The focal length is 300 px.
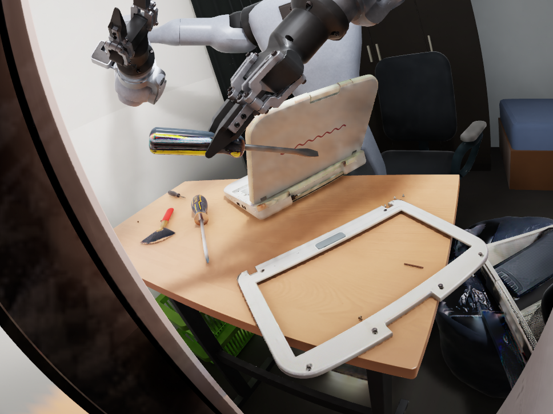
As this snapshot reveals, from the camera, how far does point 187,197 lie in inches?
29.98

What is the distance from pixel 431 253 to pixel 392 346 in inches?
5.35

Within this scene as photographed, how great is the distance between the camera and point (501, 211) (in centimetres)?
148.0

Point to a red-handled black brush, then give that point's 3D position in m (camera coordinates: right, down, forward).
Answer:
[153, 238], at (-0.248, 0.064, 0.573)

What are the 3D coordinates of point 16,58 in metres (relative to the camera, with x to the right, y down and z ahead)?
(-0.175, -0.099, 0.132)

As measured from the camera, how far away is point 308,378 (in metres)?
1.025

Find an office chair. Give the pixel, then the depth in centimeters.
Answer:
[416,91], 144.0 centimeters

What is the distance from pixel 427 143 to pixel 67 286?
180.1 cm

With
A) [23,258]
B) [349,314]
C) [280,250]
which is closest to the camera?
[23,258]

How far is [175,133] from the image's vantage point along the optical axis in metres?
0.274

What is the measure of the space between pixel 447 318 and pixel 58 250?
76.9 cm

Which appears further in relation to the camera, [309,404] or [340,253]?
[309,404]

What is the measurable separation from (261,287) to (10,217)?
28.1 centimetres

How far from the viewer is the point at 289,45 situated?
0.846ft

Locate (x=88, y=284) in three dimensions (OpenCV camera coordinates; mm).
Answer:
(-160, 67, 219)

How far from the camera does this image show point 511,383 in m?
0.384

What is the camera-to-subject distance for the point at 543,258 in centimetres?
51.7

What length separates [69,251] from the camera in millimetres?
206

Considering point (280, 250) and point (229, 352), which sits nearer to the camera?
point (280, 250)
